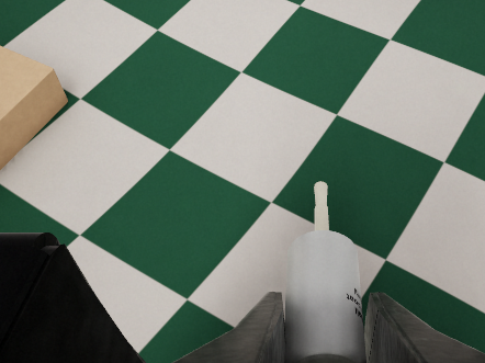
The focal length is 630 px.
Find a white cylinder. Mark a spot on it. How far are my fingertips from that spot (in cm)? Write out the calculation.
Where the fingertips would meet: pixel (323, 283), depth ≈ 12.9 cm
White cylinder: pixel (313, 256), depth ≈ 13.0 cm
Forward = object depth − fingertip depth = 13.0 − 12.9 = 0.1 cm
Right of the fingertips ≈ -0.2 cm
Down from the fingertips ≈ -0.5 cm
Total distance = √(forward² + right² + down²) = √(0.1² + (-0.2)² + (-0.5)²) = 0.5 cm
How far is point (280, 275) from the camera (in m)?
0.166
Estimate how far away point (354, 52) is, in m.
0.213
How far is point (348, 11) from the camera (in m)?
0.226
